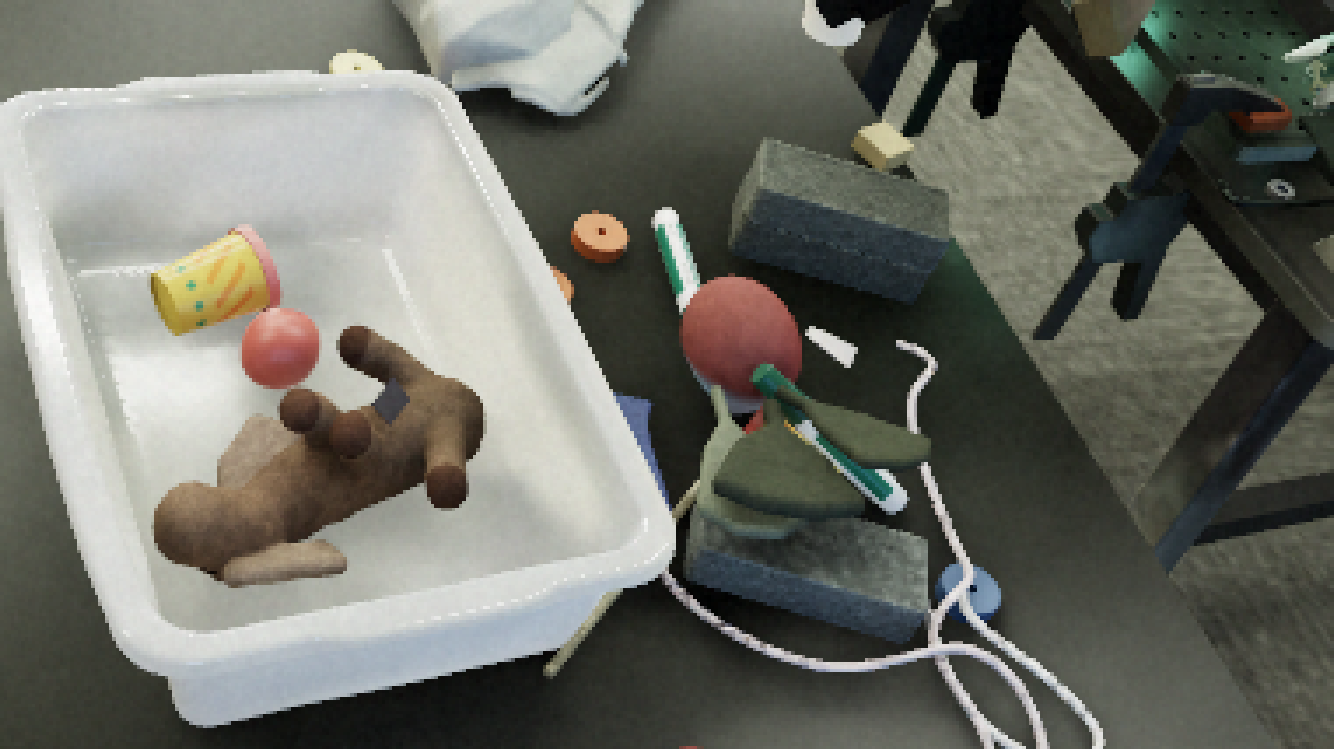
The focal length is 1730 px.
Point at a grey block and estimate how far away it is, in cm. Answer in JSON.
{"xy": [831, 204], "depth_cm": 109.2}
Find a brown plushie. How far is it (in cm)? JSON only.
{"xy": [390, 446], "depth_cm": 88.1}
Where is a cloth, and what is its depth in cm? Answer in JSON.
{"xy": [554, 8], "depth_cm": 117.3}
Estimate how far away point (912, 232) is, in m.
1.097
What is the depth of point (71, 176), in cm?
94.8
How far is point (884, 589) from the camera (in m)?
0.920
